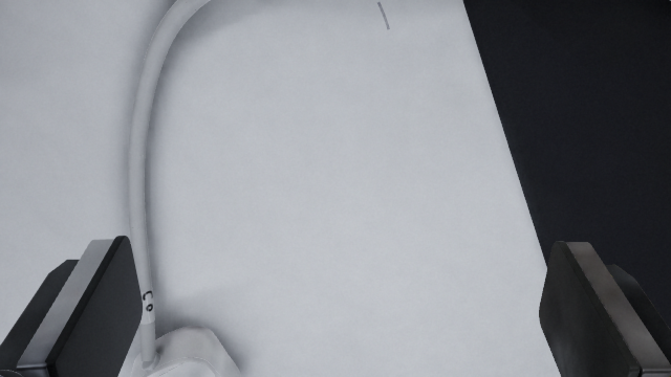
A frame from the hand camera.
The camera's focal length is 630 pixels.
Question: teleop check: sideways distance from claw to point [26, 109]?
Answer: Left by 125 millimeters

Question: depth from camera for point [46, 123]
Answer: 254 millimeters

Question: After going 63 millimeters forward, am I still short of point [26, 109]? Yes or no?
Answer: Yes

Question: Is point [7, 260] less than 420 millimeters from the gripper's fingertips? Yes or no?
Answer: Yes

